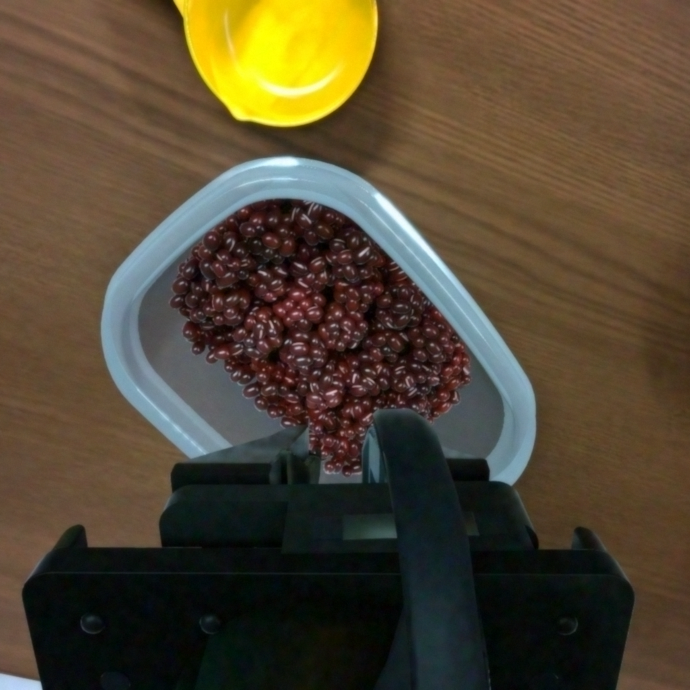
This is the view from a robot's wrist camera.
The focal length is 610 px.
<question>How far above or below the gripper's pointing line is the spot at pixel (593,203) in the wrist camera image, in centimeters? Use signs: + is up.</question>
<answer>+6.7</answer>
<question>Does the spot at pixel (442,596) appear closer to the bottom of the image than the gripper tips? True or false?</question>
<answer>True.</answer>
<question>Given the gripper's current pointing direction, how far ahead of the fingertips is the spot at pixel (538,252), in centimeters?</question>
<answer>9.1</answer>
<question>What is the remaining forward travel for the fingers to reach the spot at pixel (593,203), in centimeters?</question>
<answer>8.7</answer>
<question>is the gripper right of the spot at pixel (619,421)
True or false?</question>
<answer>False.</answer>
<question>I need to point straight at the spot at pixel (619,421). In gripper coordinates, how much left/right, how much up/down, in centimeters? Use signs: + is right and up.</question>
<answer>[+14.5, -4.7]</answer>
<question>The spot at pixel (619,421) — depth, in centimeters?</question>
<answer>32.0</answer>
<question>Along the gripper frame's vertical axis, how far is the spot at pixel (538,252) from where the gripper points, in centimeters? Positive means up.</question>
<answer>+4.5</answer>
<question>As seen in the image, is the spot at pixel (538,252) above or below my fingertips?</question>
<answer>Above.</answer>
